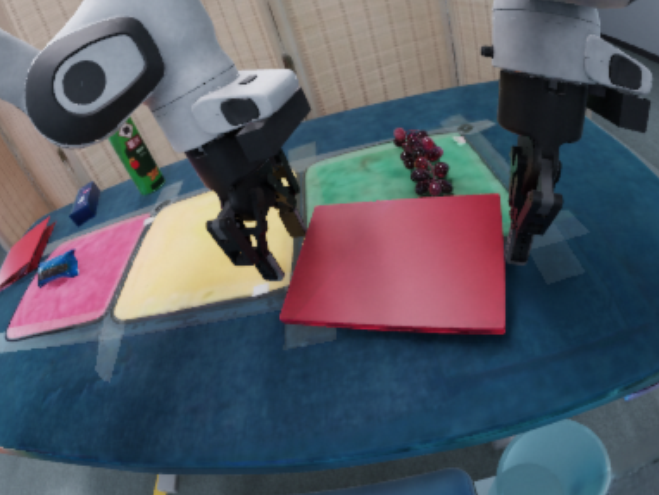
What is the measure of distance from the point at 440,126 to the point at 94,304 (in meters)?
0.66

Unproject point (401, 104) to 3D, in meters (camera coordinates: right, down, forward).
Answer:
(0.156, -0.306, 0.766)

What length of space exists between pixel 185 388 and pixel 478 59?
1.02 meters

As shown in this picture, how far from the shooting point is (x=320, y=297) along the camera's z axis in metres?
0.39

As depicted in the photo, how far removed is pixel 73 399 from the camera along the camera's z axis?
0.37m

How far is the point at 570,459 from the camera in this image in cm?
66.3

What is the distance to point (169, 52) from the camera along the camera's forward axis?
0.828 feet

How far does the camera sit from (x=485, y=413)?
0.27 m

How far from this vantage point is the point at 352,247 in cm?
41.0

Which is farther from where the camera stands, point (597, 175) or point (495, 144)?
point (495, 144)

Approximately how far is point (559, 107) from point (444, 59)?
0.91 metres

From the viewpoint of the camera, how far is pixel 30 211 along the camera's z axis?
1.06m

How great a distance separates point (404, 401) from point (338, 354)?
8.1 cm

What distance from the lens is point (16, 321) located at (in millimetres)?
525

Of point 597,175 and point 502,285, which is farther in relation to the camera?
point 597,175

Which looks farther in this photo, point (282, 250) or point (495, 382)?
point (282, 250)

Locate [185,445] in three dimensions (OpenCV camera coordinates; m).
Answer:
(-0.134, 0.188, 0.307)

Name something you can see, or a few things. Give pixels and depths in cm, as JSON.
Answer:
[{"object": "bin", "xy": [554, 487], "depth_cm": 71.5}, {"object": "green chips can", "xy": [125, 142], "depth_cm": 67.3}, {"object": "red spiral notebook", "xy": [25, 256], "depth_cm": 68.4}, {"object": "blue snack bar", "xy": [68, 261], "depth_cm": 57.5}, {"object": "red flat book", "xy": [352, 273], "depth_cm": 38.9}, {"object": "dark blue long box", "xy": [80, 213], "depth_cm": 74.9}]
